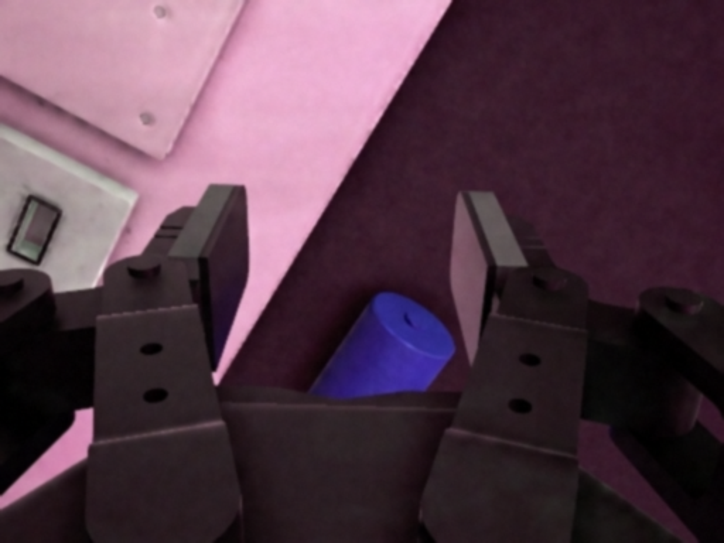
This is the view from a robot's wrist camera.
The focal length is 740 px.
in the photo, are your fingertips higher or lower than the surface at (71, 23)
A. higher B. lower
B
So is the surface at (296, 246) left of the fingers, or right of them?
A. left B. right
A
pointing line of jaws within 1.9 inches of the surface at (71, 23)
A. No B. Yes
A
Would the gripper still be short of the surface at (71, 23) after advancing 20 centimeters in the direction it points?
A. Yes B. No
B
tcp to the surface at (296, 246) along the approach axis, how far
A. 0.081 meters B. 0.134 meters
A
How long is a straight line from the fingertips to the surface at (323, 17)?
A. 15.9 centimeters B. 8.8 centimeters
B
